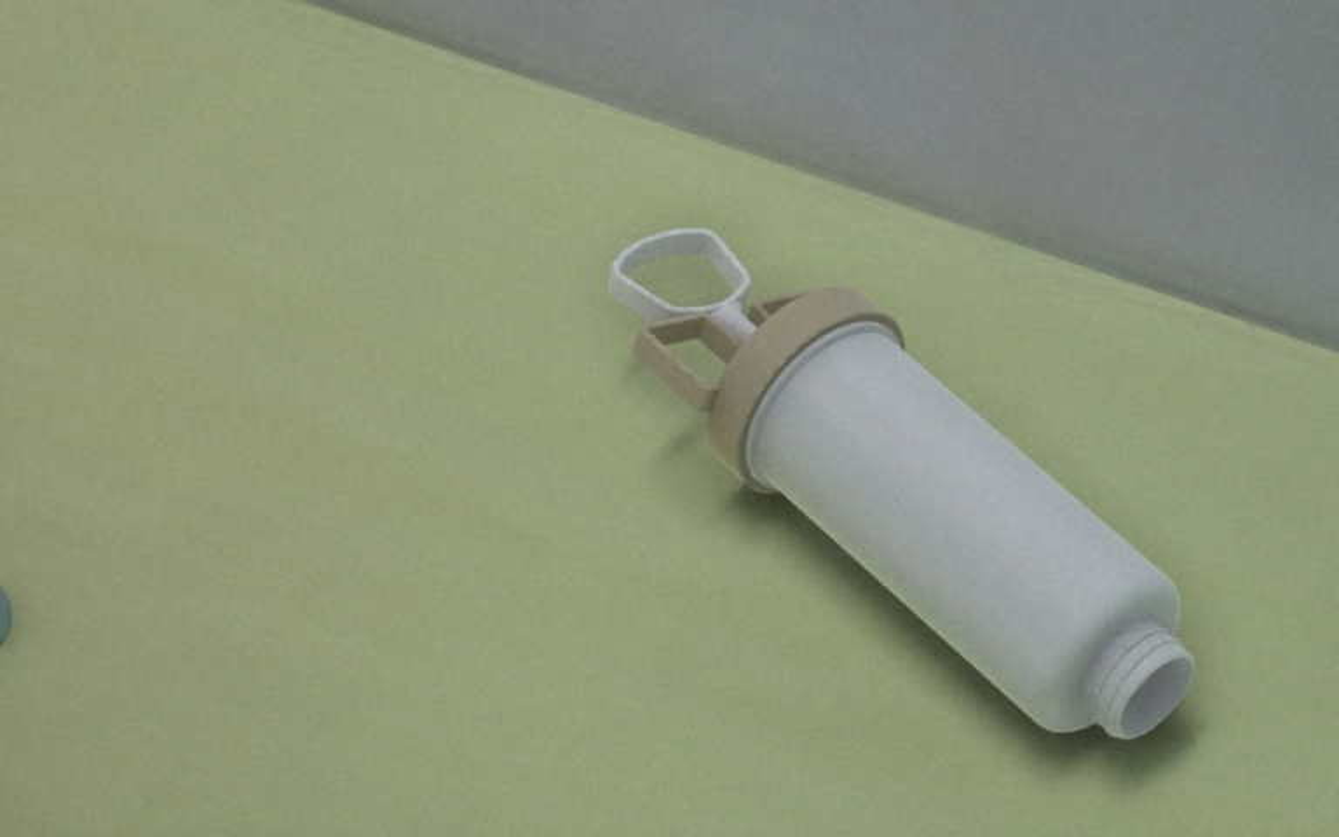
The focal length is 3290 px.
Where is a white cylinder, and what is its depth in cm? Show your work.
Position in the image: (862, 438)
Endpoints: (784, 369), (1169, 711)
Apparent span = √((1169 - 784)² + (711 - 369)²) = 515 px
Physical span ≈ 11.5 cm
Depth = focal length × physical span / apparent span = 3290 × 11.5 / 515 = 73.5 cm
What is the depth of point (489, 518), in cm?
77.7
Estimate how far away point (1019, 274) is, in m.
0.822
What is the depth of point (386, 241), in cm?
84.6
